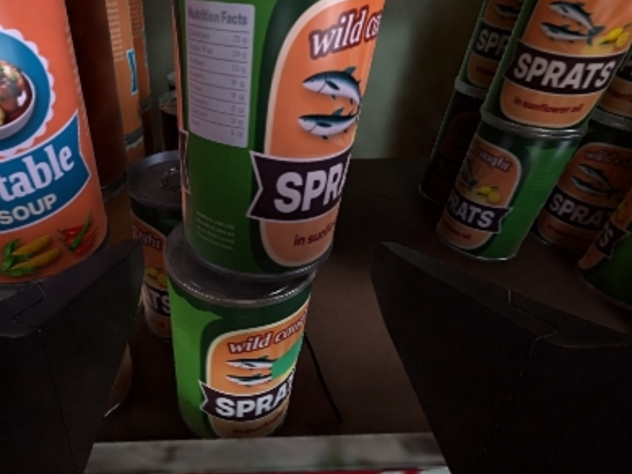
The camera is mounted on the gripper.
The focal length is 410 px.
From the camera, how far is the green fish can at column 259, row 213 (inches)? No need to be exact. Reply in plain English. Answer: The green fish can at column 259, row 213 has a depth from the camera of 4 inches.
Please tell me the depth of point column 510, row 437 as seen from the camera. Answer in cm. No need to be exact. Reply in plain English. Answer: Measured from the camera, point column 510, row 437 is 7 centimeters away.
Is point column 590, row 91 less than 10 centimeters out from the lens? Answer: nope
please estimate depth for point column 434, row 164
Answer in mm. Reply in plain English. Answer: The distance between the lens and point column 434, row 164 is 363 millimeters.
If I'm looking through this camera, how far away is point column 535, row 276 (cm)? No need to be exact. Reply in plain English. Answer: The estimated depth of point column 535, row 276 from the camera is 31 centimeters.
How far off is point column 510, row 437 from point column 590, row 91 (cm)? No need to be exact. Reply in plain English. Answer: The real-world distance between point column 590, row 91 and point column 510, row 437 is approximately 23 centimeters.
